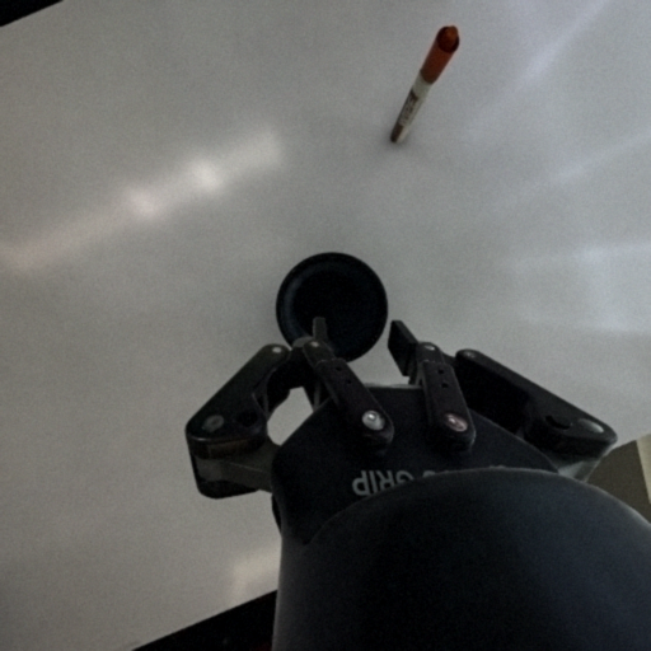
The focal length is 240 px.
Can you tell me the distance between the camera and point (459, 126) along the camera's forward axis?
0.30m

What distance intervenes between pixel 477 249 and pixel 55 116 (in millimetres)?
531

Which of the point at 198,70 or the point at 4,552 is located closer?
the point at 198,70

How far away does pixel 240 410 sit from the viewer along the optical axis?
7.8 centimetres

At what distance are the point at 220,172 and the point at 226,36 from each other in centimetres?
14.5

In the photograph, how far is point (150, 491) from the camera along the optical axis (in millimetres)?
346

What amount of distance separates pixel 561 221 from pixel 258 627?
3.614 feet

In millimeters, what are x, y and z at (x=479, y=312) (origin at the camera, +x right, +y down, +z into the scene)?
(210, -18, 331)

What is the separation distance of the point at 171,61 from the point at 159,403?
0.41m

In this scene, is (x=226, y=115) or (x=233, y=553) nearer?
(x=226, y=115)

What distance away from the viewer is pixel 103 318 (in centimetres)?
31.2

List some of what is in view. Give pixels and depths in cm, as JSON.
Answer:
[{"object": "marker", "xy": [422, 90], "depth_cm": 21.9}]

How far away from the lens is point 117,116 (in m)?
0.28

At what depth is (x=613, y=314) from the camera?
339 millimetres

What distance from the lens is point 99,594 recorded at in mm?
364

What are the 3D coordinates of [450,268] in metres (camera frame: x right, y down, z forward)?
(0.165, -0.075, 0.322)

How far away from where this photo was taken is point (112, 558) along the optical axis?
0.36 m

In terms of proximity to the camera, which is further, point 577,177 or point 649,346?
point 649,346
